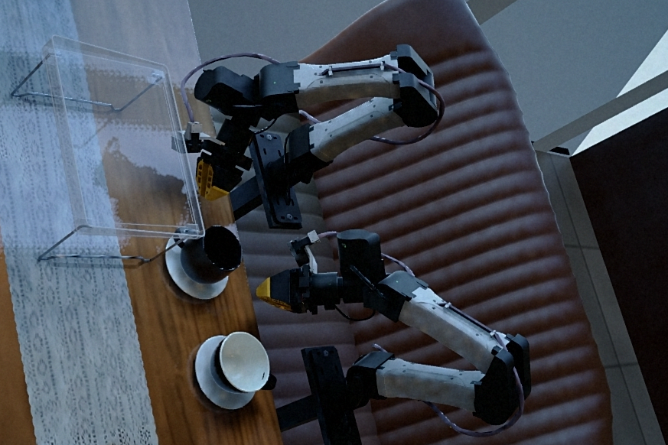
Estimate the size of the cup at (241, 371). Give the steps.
Actual span ≈ 10.4 cm
Edges: (228, 336), (250, 392)
Span in the image = √((250 − 228)² + (392 − 336)²) = 60 px
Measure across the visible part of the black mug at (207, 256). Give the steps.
Actual span ≈ 10.9 cm
Edges: (183, 270), (238, 240)
Span in the image = √((238 − 183)² + (270 − 240)²) = 63 px
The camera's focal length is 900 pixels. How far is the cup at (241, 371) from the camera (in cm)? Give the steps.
Distance from the camera = focal length × actual span ÷ span in the image = 900 × 10.4 ÷ 60 = 156.0 cm
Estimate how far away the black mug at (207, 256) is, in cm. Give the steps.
Distance from the camera = focal length × actual span ÷ span in the image = 900 × 10.9 ÷ 63 = 155.7 cm
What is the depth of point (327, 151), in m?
1.695
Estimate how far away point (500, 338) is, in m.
1.458
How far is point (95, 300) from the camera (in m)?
1.430
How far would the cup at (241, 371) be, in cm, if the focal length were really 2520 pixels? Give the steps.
Distance from the camera = focal length × actual span ÷ span in the image = 2520 × 10.4 ÷ 60 = 436.8 cm
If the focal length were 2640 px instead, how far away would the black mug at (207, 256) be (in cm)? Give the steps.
Distance from the camera = focal length × actual span ÷ span in the image = 2640 × 10.9 ÷ 63 = 456.8 cm
